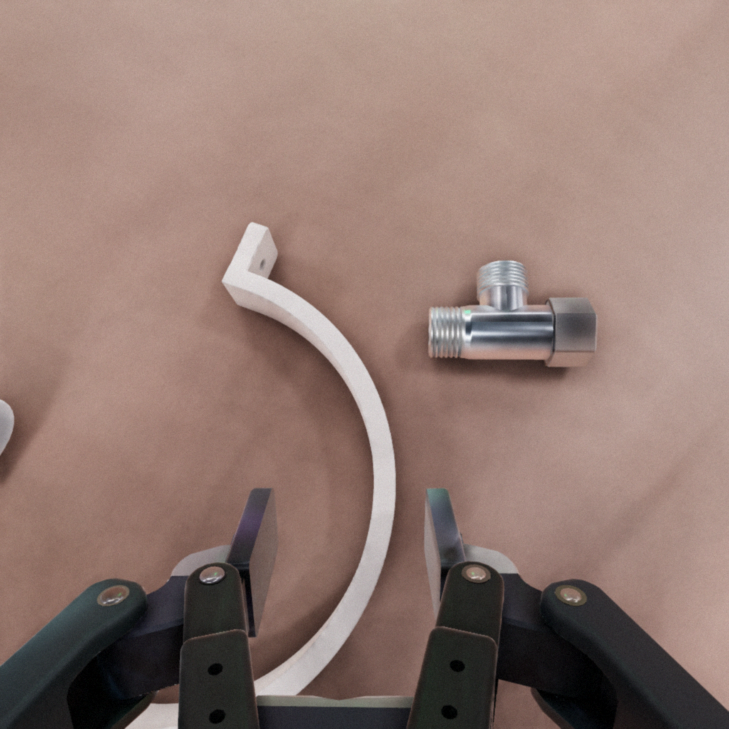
Question: Does reaching the silver metal pipe fitting near (476, 335) mean moving the hand left or right?
A) left
B) right
Answer: B

Question: If the end effector wanted to touch the white curved bracket near (279, 301), how should it shift along each of its own axes?
A) 3 cm to the right, 5 cm down, 5 cm forward
B) 3 cm to the right, 5 cm up, 5 cm forward
C) 3 cm to the left, 5 cm down, 5 cm forward
D) 3 cm to the left, 5 cm up, 5 cm forward
Answer: D

Question: Tell me how much farther the gripper must advance to line up with the spot at pixel (617, 38).
A) 14 cm
B) 8 cm
C) 4 cm
D) 26 cm
Answer: A

